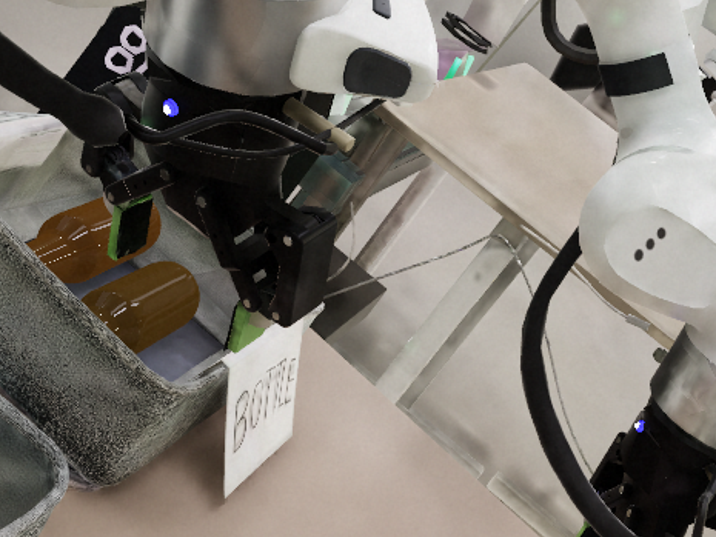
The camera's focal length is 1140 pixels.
Q1. Compare the depth of the spot at pixel (3, 56) and the spot at pixel (311, 163). Which is farther?
A1. spot at pixel (311, 163)

Q2. Which is more close to camera, the spot at pixel (539, 133) or the spot at pixel (222, 403)?
A2. spot at pixel (222, 403)

Q3. What is the distance between the spot at pixel (3, 56) and the spot at pixel (90, 120), measured point to point? Give it in mm.
A3. 40

Q4. Of the spot at pixel (34, 263) and the spot at pixel (22, 426), which sits deeper in the scene?
A4. spot at pixel (34, 263)

Q5. So how far away from us is the spot at pixel (90, 120) in this picture? Give it in mm.
A5. 426

Q6. Can you estimate how far the spot at pixel (222, 403) is from the spot at pixel (539, 133)? Give it in mm.
A6. 1557

Q7. Checking: how far is the spot at pixel (311, 163) from the spot at pixel (22, 426)? Give it in mm.
A7. 1268

